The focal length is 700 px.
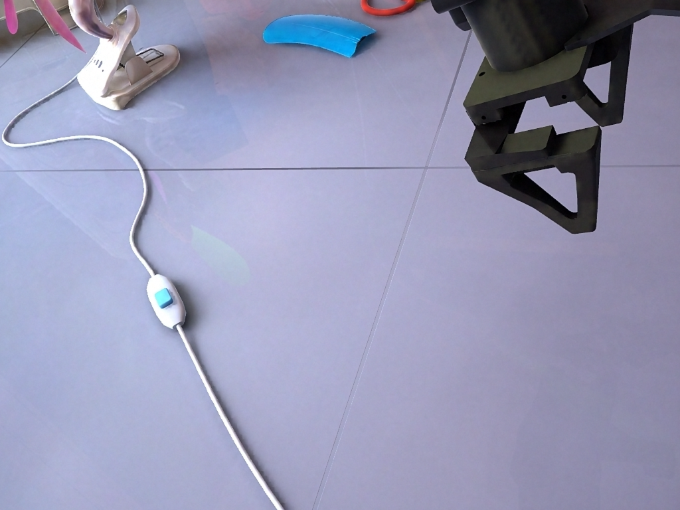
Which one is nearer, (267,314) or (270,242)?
(267,314)

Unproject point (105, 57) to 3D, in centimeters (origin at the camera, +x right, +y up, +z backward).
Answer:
(-30.4, 25.7, -91.0)

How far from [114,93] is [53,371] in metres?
0.432

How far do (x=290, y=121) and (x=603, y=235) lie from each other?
37.5cm

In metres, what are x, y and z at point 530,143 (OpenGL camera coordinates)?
(0.098, 0.058, -0.362)

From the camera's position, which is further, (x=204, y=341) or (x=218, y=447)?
(x=204, y=341)

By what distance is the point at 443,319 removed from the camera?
1.773ft

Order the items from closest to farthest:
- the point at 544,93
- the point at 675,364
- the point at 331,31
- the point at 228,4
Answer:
the point at 544,93 → the point at 675,364 → the point at 331,31 → the point at 228,4

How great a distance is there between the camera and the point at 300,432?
50.5 centimetres

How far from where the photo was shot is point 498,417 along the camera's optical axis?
18.60 inches

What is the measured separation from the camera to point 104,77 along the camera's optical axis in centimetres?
90.5

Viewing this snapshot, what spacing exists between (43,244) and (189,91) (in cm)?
27.5

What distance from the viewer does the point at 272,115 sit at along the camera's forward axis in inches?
31.63

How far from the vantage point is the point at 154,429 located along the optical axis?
21.29 inches

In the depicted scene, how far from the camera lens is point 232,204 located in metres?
0.710

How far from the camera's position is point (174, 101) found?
2.910ft

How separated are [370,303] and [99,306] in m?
0.264

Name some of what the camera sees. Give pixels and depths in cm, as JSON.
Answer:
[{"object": "blue plastic fan blade", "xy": [279, 30], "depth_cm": 92.5}, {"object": "colorful toy fan", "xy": [109, 88], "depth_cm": 92.5}, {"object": "white cord switch", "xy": [174, 318], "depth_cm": 60.3}]
